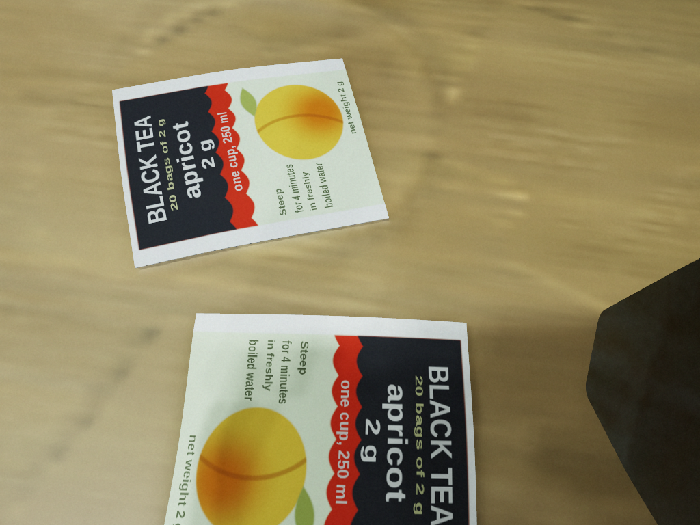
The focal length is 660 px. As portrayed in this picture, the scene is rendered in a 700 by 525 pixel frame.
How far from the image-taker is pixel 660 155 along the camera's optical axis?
17.9 centimetres

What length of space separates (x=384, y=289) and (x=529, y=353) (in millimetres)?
37

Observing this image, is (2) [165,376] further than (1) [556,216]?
No

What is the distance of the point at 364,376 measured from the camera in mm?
148

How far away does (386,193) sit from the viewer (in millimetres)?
173

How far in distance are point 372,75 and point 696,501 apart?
156 millimetres

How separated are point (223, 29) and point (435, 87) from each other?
6.7cm

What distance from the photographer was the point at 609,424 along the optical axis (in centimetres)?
7.3

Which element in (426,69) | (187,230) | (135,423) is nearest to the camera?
(135,423)

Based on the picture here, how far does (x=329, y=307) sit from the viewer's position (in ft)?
0.519

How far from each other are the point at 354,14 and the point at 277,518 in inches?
5.77

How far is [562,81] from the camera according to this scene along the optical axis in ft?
0.627

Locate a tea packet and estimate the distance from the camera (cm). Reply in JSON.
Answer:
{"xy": [303, 134], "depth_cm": 17.9}

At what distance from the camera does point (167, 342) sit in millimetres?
154

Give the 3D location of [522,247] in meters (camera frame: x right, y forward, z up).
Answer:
(0.044, 0.166, 0.004)

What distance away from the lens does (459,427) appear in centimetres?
14.3

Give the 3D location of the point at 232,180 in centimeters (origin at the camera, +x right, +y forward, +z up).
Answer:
(-3.1, 17.1, 2.1)

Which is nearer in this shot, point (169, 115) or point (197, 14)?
point (169, 115)
